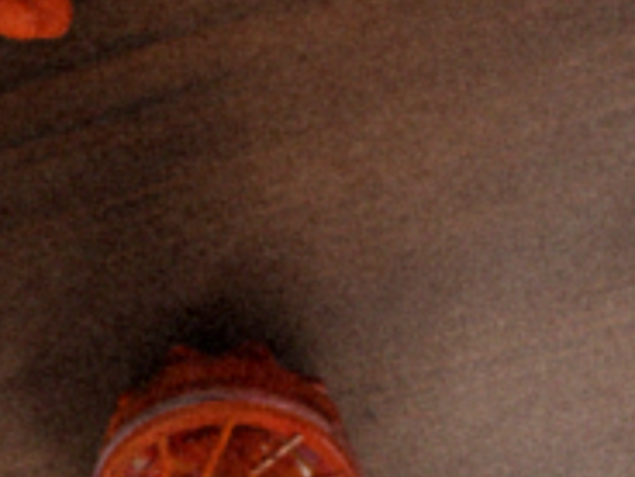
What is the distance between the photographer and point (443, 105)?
10.5 cm

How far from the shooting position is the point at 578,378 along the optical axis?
0.426 feet

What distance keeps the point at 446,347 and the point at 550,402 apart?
0.03 metres

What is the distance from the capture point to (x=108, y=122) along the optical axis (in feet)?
0.31

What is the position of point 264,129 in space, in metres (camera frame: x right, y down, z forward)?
(-0.011, -0.017, 0.100)

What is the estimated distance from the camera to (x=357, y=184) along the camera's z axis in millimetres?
106

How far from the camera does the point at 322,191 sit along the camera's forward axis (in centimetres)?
10.5

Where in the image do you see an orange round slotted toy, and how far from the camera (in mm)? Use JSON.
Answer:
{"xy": [257, 440], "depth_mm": 93}

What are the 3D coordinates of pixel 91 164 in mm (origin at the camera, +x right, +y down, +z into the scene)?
(-41, -13, 95)

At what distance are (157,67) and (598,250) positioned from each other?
0.09 m

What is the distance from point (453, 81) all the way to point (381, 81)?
0.039ft

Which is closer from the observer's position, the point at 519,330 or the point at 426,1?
the point at 426,1

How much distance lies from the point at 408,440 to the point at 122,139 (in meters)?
0.09

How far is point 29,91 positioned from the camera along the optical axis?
0.295 ft

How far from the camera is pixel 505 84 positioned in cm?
10.6

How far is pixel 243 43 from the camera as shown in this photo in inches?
3.74
